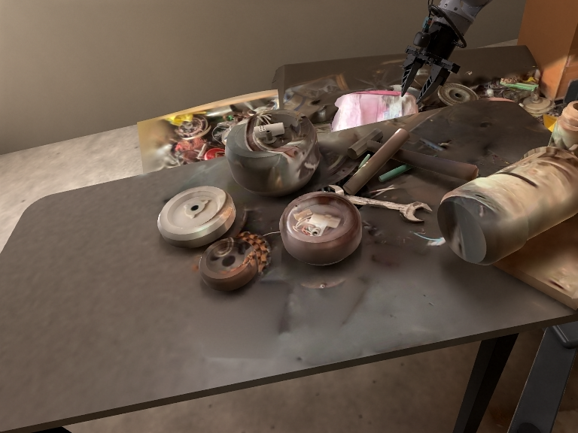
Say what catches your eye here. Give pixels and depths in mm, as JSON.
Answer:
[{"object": "round brownish housing", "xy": [309, 230], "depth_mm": 765}, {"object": "spanner", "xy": [409, 208], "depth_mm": 835}, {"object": "brown pipe", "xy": [351, 189], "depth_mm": 884}, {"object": "hammer", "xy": [442, 166], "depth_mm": 851}, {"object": "round motor component", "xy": [214, 267], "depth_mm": 772}, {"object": "motor housing", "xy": [288, 139], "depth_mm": 935}]

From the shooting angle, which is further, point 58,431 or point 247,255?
point 58,431

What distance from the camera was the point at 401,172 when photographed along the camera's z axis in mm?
925

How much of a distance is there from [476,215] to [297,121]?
490 millimetres

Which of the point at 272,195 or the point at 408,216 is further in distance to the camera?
the point at 272,195

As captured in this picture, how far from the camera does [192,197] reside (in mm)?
938

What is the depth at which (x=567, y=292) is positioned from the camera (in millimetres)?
624

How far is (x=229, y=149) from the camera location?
90.3cm

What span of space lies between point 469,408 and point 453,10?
0.936m

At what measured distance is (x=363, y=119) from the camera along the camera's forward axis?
6.477 feet

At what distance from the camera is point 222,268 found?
76.7 centimetres

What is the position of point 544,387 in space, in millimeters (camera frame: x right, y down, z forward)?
(730, 489, 1133)

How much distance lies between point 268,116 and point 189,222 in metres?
0.331

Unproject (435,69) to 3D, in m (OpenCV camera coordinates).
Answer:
(0.313, -0.314, 0.847)

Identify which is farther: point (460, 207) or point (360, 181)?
point (360, 181)

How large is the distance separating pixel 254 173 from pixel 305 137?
0.139 meters

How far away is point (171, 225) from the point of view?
33.99 inches

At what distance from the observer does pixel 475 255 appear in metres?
0.632
